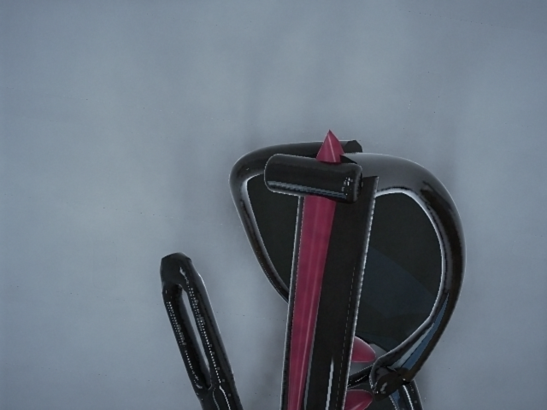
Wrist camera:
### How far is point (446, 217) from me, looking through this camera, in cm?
7.8 cm.

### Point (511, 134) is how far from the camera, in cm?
10.3 cm.

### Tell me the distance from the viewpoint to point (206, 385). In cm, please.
6.8 cm.

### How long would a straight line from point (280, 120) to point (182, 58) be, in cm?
2.3 cm.

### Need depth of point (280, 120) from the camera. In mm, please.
102 mm.

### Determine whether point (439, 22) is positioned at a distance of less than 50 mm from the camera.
Nope.

